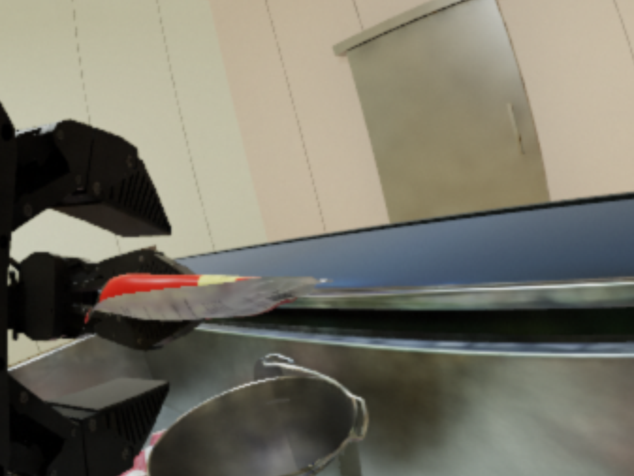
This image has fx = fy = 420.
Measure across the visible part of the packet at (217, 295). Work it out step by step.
True size ≈ 15.0 cm
Edges: (96, 299), (310, 292)
Size in pixels = sqrt((310 - 96)^2 + (299 - 292)^2) = 214 px
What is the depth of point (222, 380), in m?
0.690
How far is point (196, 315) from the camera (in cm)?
25.5
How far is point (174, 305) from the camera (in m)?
0.250
